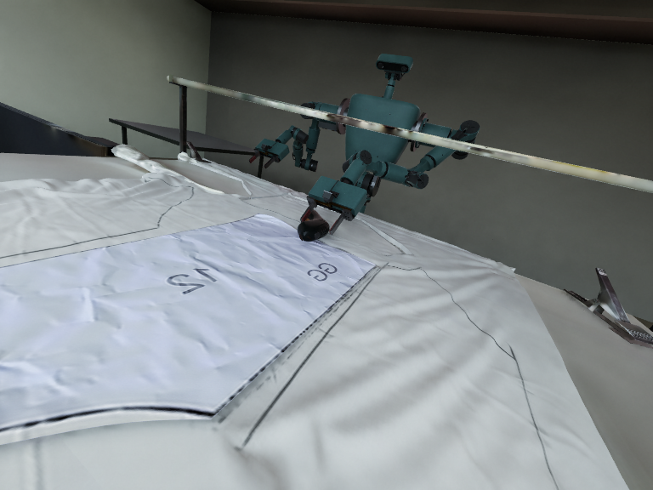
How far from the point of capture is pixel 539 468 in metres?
0.267

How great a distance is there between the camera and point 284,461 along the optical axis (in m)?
0.225

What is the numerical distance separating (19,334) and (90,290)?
0.082m

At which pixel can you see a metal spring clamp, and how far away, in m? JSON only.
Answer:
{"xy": [601, 302], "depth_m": 0.710}

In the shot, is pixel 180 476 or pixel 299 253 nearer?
pixel 180 476

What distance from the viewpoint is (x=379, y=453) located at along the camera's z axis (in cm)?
24.6

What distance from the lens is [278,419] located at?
9.87 inches

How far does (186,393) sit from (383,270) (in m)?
0.472

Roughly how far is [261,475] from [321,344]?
166mm

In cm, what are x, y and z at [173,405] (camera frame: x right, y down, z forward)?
(-13.9, 14.5, 23.2)

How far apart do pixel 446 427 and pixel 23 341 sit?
44.8cm

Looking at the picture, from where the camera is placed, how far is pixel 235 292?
400 mm

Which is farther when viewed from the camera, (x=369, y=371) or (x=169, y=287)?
(x=169, y=287)

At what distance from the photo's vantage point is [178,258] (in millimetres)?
450

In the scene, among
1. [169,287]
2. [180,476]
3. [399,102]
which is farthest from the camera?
[399,102]

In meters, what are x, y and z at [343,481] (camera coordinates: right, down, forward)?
(0.015, 0.205, 0.222)

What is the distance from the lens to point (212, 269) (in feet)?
1.447

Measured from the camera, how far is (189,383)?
253 millimetres

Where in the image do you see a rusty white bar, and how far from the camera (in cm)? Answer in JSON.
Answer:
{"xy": [635, 185], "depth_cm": 63.1}

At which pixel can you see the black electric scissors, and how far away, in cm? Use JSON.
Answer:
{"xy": [316, 223], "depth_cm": 67.4}
